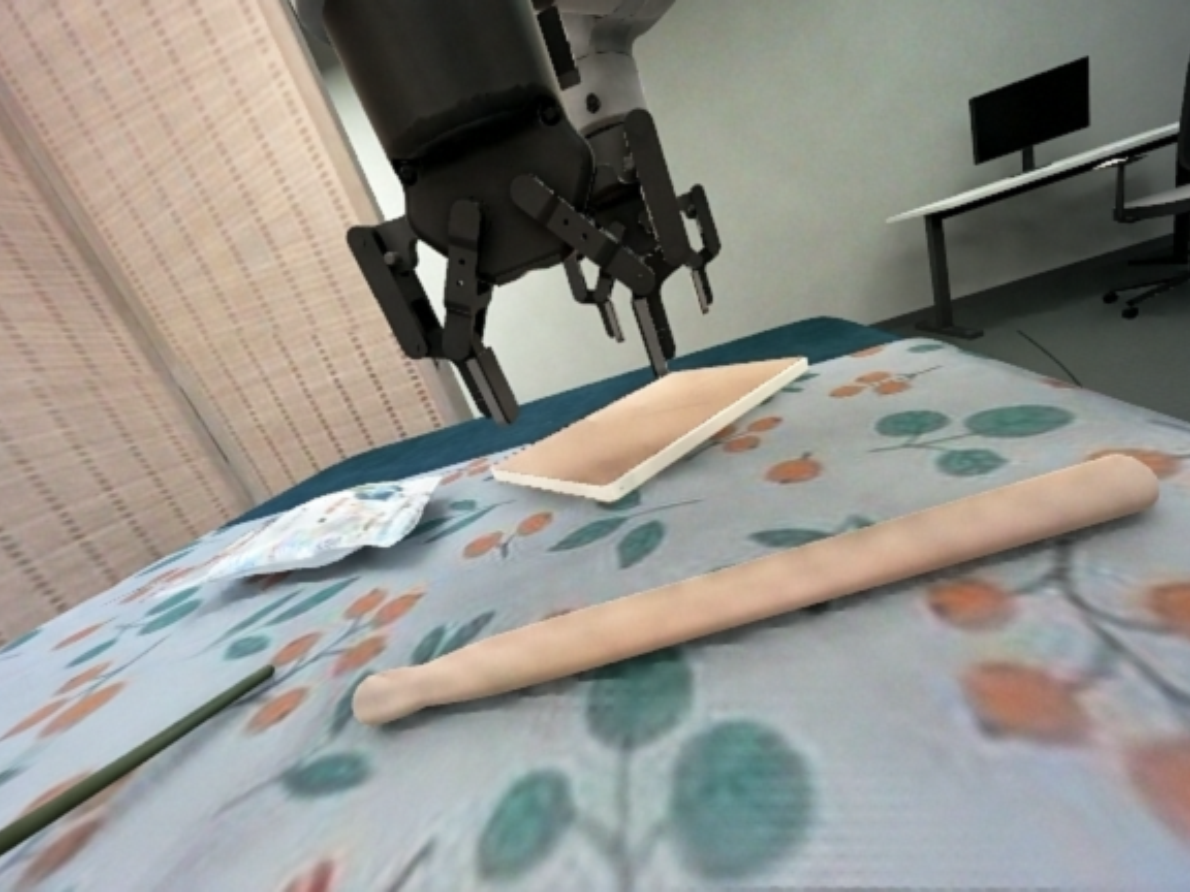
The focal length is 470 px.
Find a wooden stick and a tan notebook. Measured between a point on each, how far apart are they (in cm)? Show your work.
Wooden stick: pixel (1089, 496), depth ≈ 12.5 cm
Tan notebook: pixel (593, 447), depth ≈ 31.8 cm
Gap across the image ≈ 14.6 cm
Depth gap = 31.8 − 12.5 = 19.3 cm
Straight-line distance = √(gap across the image² + depth gap²) = √(14.6² + 19.3²) = 24.2 cm
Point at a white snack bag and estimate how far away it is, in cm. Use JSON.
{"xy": [300, 544], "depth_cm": 27.3}
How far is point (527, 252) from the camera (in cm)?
20.4
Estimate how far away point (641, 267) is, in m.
0.20
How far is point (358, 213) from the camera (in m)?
0.63
